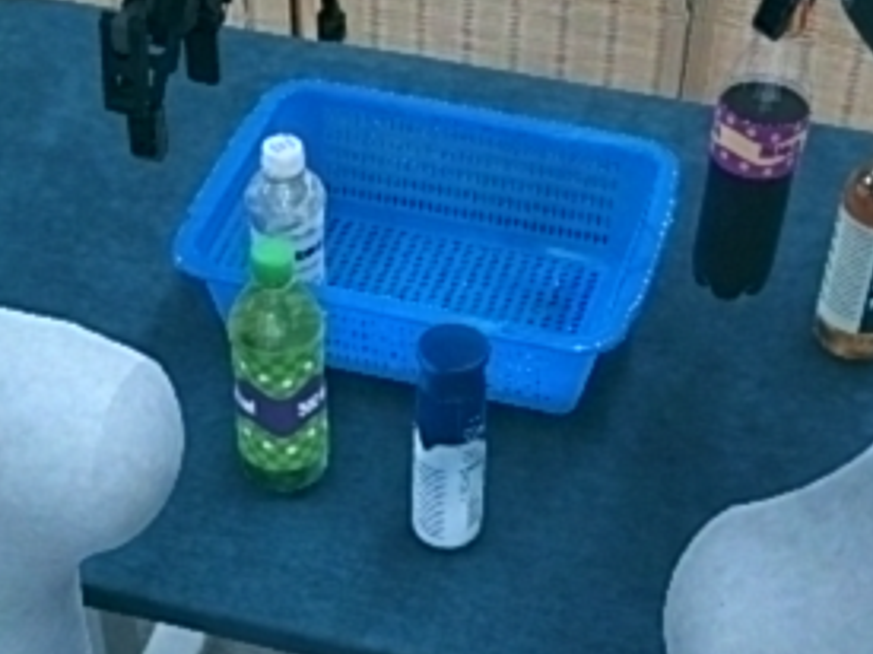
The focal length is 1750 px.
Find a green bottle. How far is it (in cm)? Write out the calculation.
Location: (268, 436)
Endpoints: (235, 387), (323, 383)
Size in the image = sqrt((323 - 235)^2 + (387 - 383)^2) = 88 px
Real size: about 6.1 cm
Distance = focal length * real size / size in the image = 1750 * 6.1 / 88 = 121.3 cm
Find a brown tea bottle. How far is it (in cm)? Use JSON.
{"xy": [865, 261], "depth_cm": 131.8}
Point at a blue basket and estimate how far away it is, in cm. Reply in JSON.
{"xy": [220, 230], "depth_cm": 136.4}
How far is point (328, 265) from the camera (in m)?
1.46
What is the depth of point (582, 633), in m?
1.20
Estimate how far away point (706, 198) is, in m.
1.25
